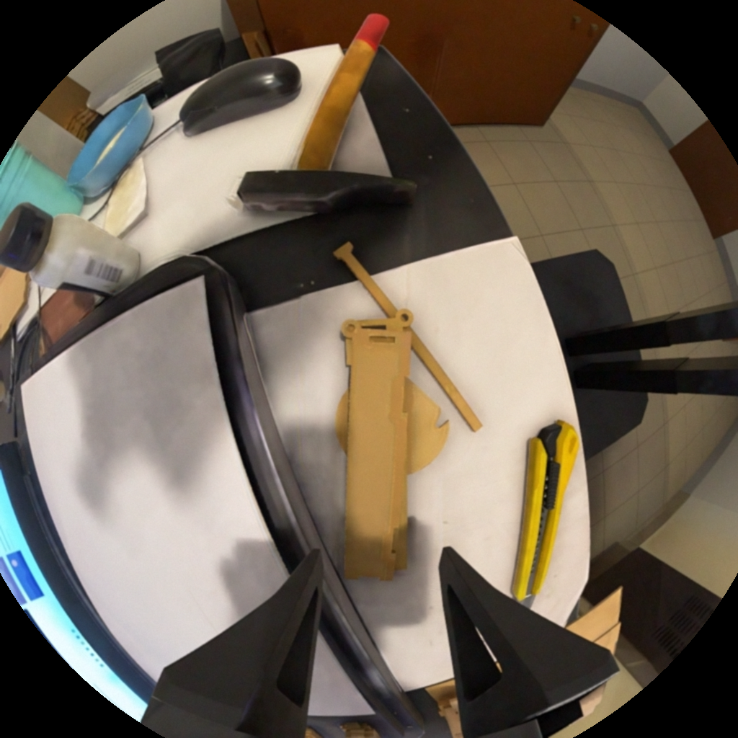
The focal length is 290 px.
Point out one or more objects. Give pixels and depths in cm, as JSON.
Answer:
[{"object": "hammer", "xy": [300, 193], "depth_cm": 12.3}, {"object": "yellow utility knife", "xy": [557, 446], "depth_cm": 12.6}, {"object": "bottle", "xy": [91, 265], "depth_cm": 10.1}, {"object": "white paper sheet", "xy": [167, 536], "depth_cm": 10.5}, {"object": "black computer mouse", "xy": [230, 86], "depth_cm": 11.8}, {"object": "blue bowl", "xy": [125, 150], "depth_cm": 12.7}]

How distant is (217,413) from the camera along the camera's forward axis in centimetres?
10.6

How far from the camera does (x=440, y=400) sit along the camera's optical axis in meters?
0.137

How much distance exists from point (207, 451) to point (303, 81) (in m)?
0.263

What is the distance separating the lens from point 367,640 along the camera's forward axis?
128 millimetres

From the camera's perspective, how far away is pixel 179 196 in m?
0.142

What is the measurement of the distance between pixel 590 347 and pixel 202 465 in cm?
78.4

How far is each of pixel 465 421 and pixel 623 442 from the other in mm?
1373

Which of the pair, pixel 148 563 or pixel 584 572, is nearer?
pixel 148 563

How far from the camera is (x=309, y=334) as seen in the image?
0.139 metres

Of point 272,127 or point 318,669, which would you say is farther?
point 272,127

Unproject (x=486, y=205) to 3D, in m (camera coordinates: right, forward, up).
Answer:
(0.069, 0.141, 0.096)

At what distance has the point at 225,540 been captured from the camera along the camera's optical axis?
10.4 centimetres

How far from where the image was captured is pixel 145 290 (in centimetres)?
12.3

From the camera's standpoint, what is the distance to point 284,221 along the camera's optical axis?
0.140 meters

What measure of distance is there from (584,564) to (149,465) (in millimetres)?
276

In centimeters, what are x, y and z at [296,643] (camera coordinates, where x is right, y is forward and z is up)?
(-2.4, 6.4, -9.2)
